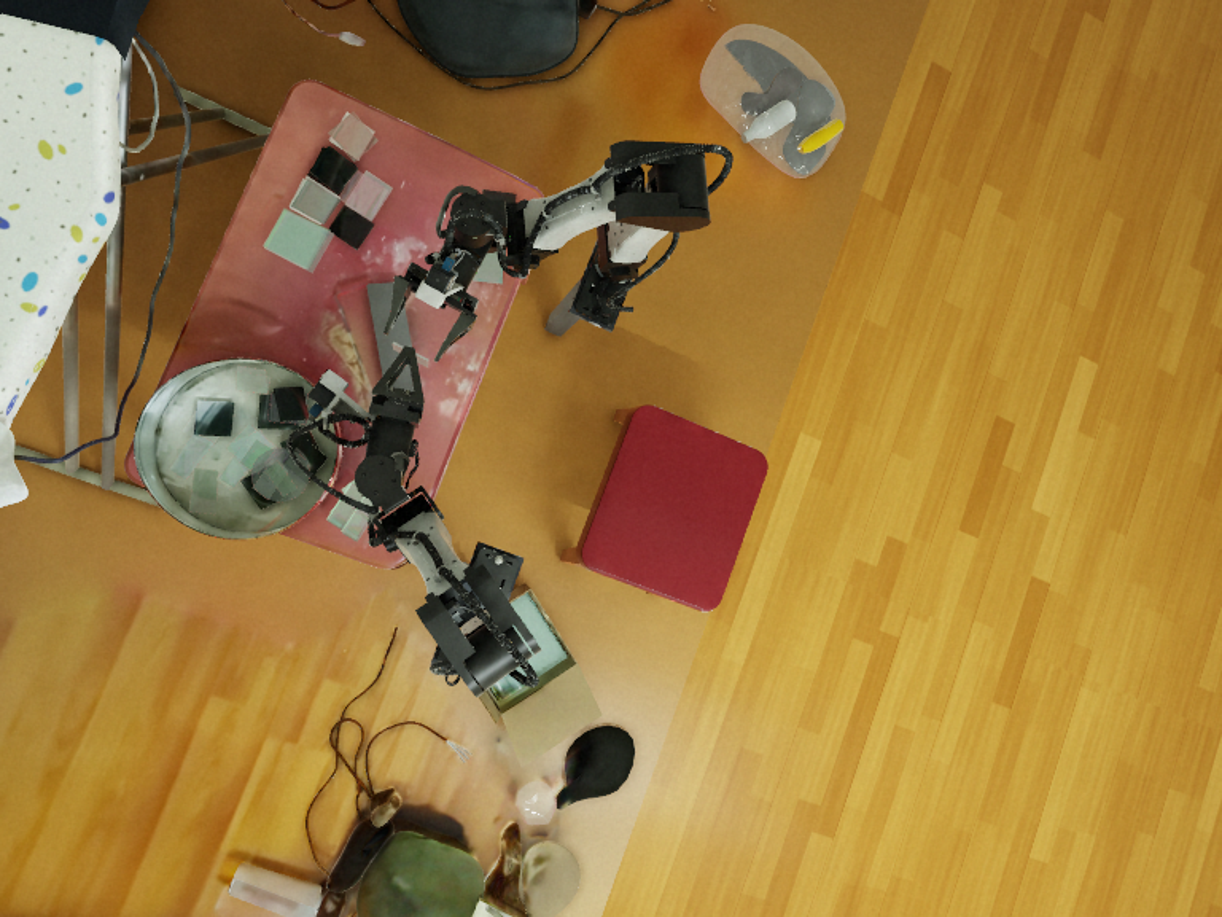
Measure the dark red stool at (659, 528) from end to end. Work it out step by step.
Physical size ≈ 36.1 cm
Edges: (637, 589), (698, 423)
Size in the image = √((698 - 637)² + (589 - 423)²) = 177 px
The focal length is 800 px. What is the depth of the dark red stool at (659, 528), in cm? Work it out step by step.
Depth = focal length · physical size / size in the image = 800 · 36.1 / 177 = 163.2 cm
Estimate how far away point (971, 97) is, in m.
2.207
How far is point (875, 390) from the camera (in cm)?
212.0
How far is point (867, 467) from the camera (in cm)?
211.0
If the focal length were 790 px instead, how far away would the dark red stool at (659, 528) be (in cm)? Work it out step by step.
Depth = focal length · physical size / size in the image = 790 · 36.1 / 177 = 161.1 cm
